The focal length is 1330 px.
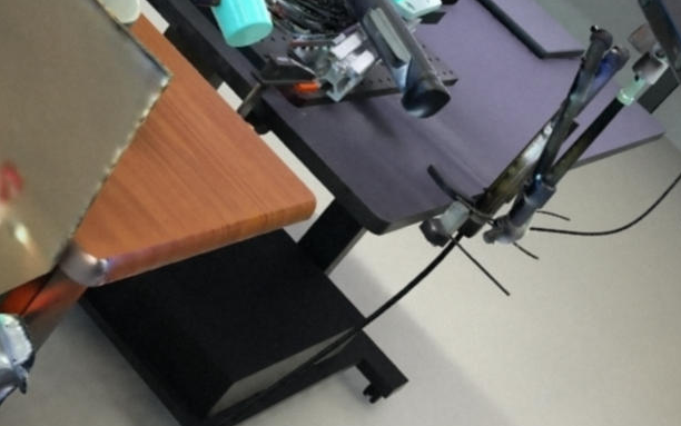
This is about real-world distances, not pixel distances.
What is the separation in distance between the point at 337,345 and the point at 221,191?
503mm

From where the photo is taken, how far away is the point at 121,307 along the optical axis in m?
2.04

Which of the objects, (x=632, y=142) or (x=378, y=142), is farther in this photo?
(x=632, y=142)

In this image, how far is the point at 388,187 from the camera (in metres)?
1.33

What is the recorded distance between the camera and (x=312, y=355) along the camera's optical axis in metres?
2.26

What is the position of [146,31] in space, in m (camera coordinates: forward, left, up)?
(1.232, 0.181, 0.169)

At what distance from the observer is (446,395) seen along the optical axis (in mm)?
2763

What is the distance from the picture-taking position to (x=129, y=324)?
204.2 centimetres

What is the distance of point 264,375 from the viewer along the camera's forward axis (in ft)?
6.87

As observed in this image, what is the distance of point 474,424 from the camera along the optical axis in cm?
275.0

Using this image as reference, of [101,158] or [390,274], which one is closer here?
[101,158]

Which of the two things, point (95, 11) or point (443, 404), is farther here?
point (443, 404)

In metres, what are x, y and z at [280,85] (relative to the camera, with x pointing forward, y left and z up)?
(1.335, 0.060, 0.129)

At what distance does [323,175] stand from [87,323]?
0.98 meters

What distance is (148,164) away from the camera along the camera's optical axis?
104.9 cm

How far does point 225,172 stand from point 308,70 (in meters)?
0.24

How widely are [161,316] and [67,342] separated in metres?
0.18
